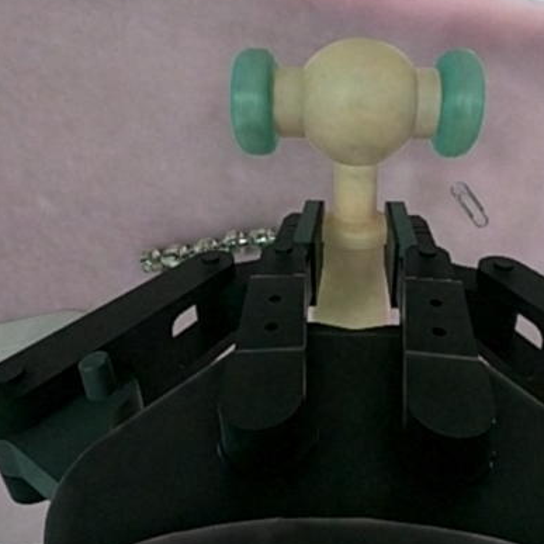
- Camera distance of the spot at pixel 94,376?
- About 8.5cm
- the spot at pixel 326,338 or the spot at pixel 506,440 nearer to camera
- The spot at pixel 506,440
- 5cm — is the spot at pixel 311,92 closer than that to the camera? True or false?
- False
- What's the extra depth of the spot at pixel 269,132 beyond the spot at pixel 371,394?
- About 5.0cm
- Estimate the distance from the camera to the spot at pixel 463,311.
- About 8.0cm
